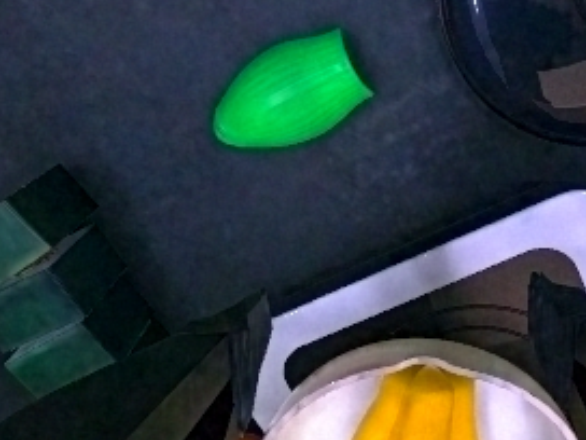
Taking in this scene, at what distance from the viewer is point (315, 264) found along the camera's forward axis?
0.827ft

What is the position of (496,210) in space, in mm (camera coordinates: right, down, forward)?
(72, -3, 209)

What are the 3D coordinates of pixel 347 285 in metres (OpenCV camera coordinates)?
(0.020, 0.023, 0.215)

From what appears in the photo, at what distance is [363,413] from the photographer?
23.1 cm

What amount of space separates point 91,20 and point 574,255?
18.3 cm

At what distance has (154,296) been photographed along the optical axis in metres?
0.269

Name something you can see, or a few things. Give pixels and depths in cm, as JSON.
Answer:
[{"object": "dark green block", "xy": [7, 309], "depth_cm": 23.3}]

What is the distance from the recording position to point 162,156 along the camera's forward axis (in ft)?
0.797

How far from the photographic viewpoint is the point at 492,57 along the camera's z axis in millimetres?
196

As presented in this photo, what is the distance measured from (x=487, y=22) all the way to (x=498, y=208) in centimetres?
6.2

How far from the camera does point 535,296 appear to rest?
5.28 inches

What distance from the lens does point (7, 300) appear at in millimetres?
232

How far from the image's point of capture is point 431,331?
21.7 cm

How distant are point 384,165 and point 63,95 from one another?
0.387ft
